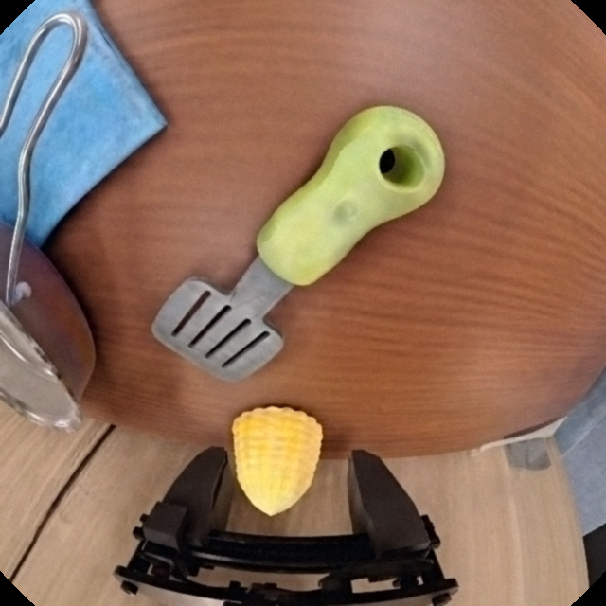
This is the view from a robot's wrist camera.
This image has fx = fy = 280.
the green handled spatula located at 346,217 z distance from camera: 5.3 centimetres
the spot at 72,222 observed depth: 6.5 centimetres
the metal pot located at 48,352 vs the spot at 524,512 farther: the spot at 524,512
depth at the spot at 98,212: 6.4 centimetres
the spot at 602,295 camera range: 7.8 centimetres
